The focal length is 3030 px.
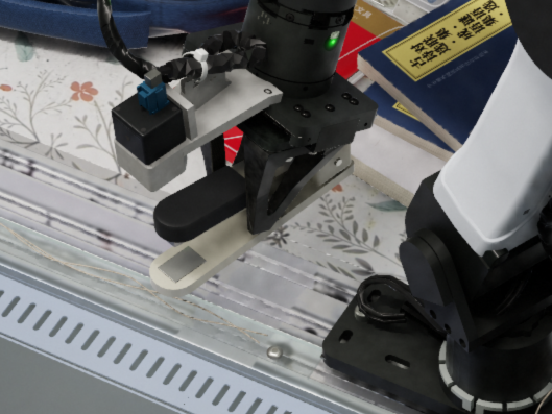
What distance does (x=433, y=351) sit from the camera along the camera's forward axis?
5.696 ft

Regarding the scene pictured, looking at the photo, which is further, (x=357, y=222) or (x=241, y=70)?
(x=357, y=222)

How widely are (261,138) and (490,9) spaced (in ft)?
0.90

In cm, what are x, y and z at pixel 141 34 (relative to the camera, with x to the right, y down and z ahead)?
(-8.4, -10.8, 190.1)

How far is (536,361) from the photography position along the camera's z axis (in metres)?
1.68

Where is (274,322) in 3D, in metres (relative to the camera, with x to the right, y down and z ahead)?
(-0.001, 0.068, 1.784)

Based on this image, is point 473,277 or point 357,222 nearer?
point 473,277

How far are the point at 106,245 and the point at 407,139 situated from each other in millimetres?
194

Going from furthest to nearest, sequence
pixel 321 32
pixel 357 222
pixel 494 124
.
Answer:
pixel 357 222 > pixel 321 32 > pixel 494 124

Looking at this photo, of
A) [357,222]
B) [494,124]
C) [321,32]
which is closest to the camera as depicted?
[494,124]

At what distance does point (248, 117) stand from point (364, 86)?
0.25 m

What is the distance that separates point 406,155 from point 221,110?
0.21 m

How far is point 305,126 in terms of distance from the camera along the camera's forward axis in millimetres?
1663

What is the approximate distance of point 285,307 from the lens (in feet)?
5.88

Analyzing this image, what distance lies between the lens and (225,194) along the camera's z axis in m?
1.72

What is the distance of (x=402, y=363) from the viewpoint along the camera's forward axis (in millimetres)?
1736

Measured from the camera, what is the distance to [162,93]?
5.351 feet

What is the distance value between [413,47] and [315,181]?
14.2 centimetres

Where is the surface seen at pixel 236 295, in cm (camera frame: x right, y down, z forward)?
(-2.4, 5.3, 180.8)

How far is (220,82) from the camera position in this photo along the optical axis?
167.1cm

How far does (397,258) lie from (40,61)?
28.2 centimetres

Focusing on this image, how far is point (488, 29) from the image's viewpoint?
6.190 feet

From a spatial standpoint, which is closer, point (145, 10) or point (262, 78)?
point (262, 78)
